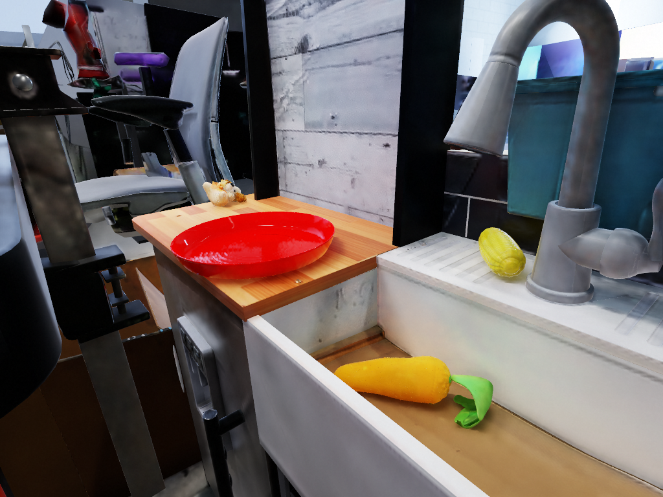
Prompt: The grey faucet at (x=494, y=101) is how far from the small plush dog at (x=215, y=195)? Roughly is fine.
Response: 51 centimetres.

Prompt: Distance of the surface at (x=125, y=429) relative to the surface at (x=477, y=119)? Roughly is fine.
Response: 28 centimetres.

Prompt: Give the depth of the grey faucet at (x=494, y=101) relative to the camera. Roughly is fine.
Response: 22 centimetres.

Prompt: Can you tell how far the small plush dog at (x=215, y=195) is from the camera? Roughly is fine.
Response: 64 centimetres.

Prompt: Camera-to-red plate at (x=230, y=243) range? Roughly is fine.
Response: 45 centimetres.

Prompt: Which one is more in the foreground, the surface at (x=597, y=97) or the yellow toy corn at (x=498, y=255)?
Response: The surface at (x=597, y=97).

